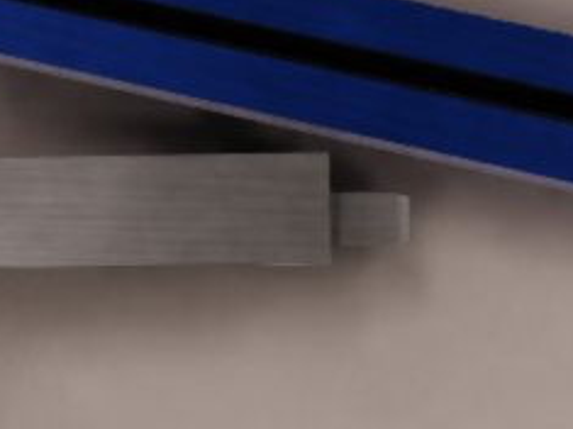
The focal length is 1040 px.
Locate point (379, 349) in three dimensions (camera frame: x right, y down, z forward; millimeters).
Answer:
(17, 26, 208)

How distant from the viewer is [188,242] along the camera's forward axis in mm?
186

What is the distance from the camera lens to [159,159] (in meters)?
0.185

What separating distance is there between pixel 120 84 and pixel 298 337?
61mm

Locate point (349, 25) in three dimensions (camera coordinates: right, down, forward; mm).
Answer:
(11, -34, 192)

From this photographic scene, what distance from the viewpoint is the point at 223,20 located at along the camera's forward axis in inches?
7.52

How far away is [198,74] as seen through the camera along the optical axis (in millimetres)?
190

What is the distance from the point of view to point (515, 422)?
0.210 meters

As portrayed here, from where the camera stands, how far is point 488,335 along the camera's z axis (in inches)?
8.25

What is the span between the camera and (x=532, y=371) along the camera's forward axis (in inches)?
8.27

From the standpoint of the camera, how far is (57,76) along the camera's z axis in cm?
20.5
